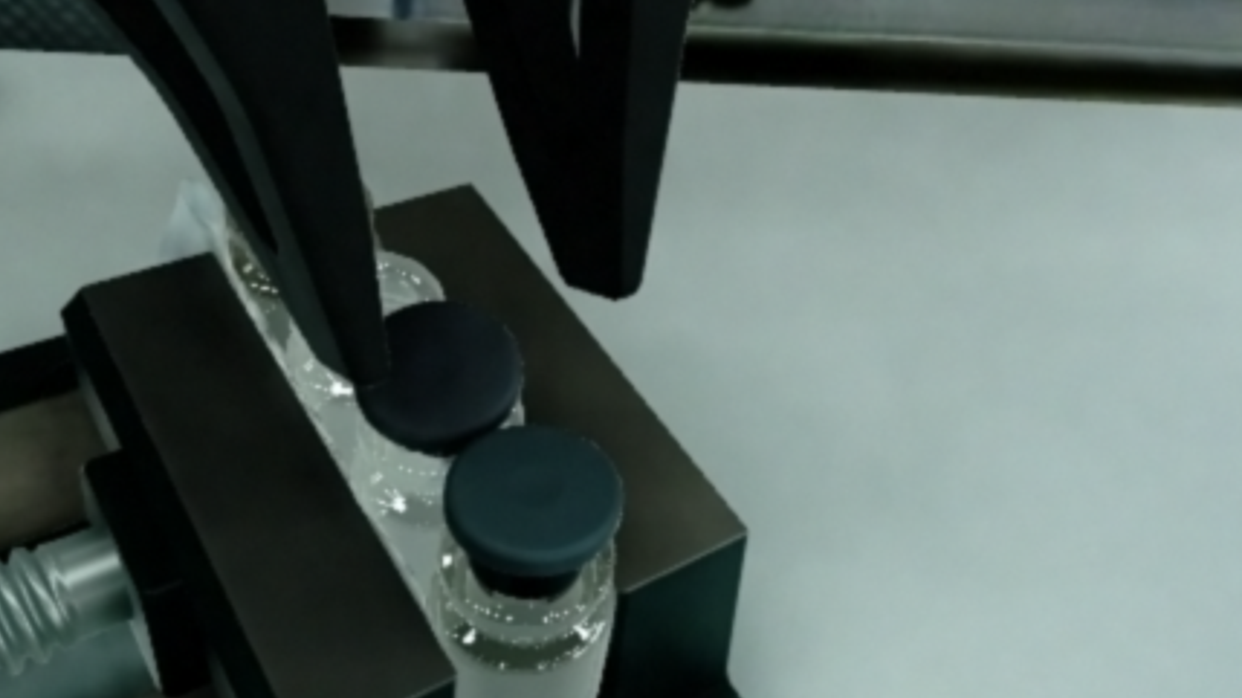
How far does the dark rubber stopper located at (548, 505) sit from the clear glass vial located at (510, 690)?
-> 25 millimetres
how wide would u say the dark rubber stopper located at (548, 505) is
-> 18 millimetres
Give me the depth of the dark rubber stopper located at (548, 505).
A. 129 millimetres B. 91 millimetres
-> A
